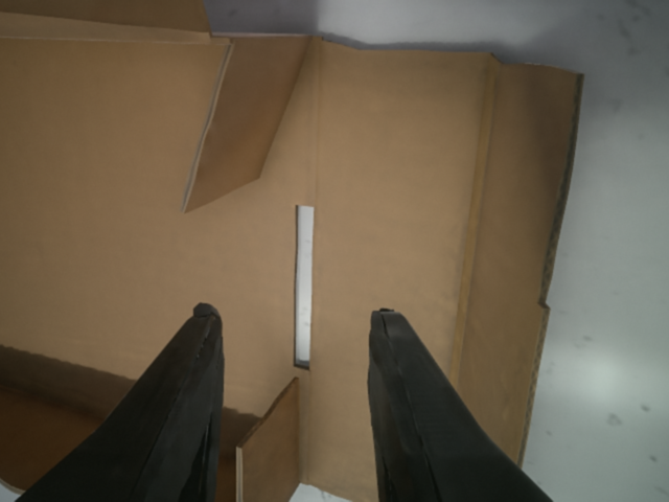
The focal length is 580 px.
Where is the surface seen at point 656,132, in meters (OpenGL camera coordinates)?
(0.080, 0.029, -0.149)

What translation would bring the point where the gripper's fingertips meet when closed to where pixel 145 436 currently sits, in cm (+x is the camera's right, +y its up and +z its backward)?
(-1.4, -0.5, 3.6)

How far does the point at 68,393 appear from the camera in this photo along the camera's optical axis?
25.5 centimetres

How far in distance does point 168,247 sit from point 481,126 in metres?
0.117

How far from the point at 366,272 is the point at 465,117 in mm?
56

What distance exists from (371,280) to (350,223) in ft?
0.064

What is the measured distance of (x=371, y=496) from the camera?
0.210 metres

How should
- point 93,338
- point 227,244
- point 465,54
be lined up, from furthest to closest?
point 93,338 → point 227,244 → point 465,54

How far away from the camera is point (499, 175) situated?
0.486 ft

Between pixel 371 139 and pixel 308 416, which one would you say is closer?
pixel 371 139

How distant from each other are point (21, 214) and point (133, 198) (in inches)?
2.30

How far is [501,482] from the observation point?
0.056m

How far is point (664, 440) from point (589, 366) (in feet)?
0.097

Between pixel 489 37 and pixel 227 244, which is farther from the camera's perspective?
pixel 227 244

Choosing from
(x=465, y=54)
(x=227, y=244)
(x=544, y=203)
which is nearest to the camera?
(x=544, y=203)

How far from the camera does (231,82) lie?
0.136m

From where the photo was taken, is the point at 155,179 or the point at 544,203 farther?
the point at 155,179

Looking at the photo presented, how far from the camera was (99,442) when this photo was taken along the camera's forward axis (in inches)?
2.35

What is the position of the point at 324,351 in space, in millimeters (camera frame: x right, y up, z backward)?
(-3, -34, -199)

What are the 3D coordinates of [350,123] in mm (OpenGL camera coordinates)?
(5, 37, -172)

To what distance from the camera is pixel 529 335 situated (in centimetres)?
12.6

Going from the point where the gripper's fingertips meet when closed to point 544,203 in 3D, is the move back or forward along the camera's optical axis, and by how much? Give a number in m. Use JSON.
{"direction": "forward", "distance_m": 0.024}

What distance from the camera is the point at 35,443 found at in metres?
0.232

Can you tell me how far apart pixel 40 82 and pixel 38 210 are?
0.166ft

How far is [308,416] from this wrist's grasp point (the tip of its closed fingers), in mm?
122

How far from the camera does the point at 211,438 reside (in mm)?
86

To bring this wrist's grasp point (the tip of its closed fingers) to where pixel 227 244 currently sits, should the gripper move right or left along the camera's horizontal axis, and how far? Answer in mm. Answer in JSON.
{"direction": "left", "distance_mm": 31}
